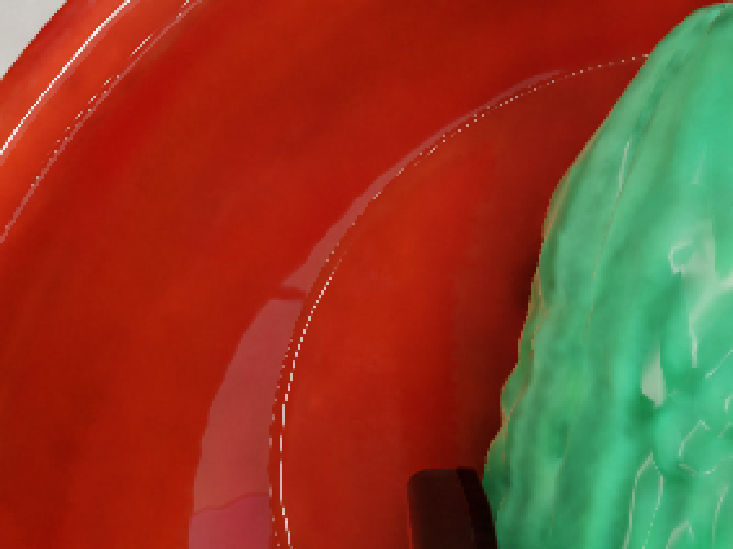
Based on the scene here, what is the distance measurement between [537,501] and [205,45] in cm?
4.8

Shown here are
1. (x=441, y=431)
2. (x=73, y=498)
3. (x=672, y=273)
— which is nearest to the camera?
(x=672, y=273)

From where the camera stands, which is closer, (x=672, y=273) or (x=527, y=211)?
(x=672, y=273)

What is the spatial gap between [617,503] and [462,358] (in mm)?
46

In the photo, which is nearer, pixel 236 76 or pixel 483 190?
pixel 236 76

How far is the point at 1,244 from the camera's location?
0.429 feet

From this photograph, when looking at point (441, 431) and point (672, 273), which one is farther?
point (441, 431)

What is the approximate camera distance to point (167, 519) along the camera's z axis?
179 mm

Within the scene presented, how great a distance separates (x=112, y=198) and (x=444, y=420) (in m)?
0.06

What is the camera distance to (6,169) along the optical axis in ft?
0.42

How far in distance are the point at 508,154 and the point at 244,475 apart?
44 millimetres

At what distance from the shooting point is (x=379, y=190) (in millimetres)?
179

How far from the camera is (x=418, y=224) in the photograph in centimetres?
18.1

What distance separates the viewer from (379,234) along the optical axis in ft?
0.60

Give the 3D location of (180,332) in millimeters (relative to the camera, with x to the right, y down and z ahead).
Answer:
(-18, 6, 172)

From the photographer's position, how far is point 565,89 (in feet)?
0.58

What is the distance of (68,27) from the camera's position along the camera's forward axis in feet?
0.41

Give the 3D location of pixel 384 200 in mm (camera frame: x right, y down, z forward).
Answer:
(2, -8, 180)

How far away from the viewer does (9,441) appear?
0.492 ft

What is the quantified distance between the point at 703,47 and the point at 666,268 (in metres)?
0.02

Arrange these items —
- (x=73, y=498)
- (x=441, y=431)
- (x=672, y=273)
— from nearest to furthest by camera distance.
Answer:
(x=672, y=273) → (x=73, y=498) → (x=441, y=431)

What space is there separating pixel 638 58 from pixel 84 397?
0.07 meters

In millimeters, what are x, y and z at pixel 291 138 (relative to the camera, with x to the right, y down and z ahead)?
(-7, -13, 166)
